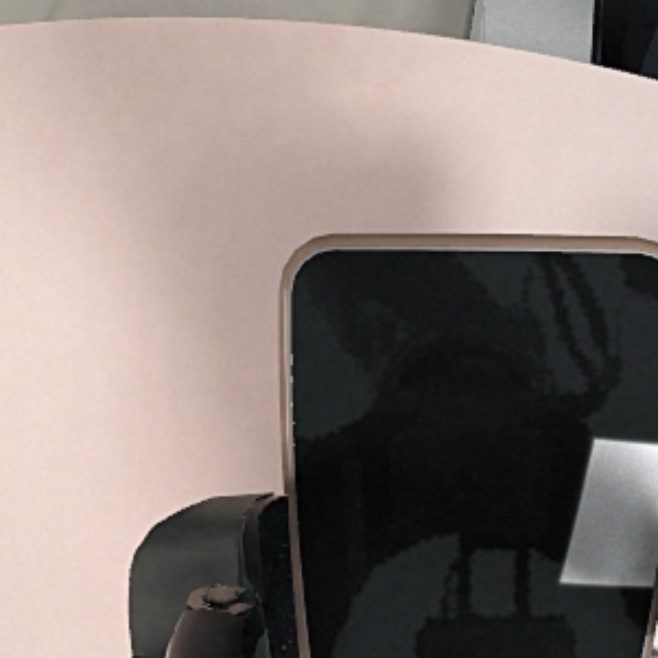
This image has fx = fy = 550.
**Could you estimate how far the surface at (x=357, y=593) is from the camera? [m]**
Approximately 0.104 m

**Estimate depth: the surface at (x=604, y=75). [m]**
Approximately 0.187 m

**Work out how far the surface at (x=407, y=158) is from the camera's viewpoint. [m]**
Approximately 0.202 m

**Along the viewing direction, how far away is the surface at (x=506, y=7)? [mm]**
Approximately 580 mm

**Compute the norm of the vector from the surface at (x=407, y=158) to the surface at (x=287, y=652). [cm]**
Approximately 17.2 cm

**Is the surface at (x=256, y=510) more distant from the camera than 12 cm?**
Nope

